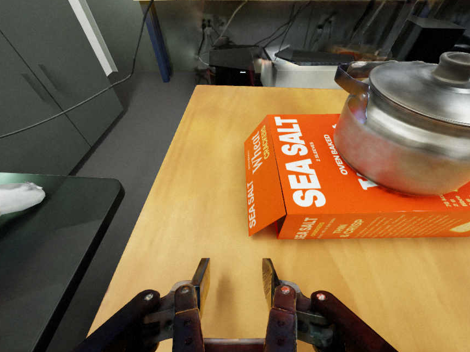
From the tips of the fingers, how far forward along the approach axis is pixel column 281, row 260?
3.1 centimeters.

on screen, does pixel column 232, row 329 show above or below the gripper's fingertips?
Below.

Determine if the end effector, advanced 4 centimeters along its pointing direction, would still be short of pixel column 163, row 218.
Yes.

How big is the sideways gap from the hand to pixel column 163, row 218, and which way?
8.1 centimeters left.

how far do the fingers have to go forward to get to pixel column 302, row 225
1.6 centimeters.

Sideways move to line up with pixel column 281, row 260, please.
4.4 centimeters right.

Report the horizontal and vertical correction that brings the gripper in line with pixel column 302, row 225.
6.0 centimeters right, then 2.8 centimeters up.

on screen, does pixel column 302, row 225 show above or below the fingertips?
Above.

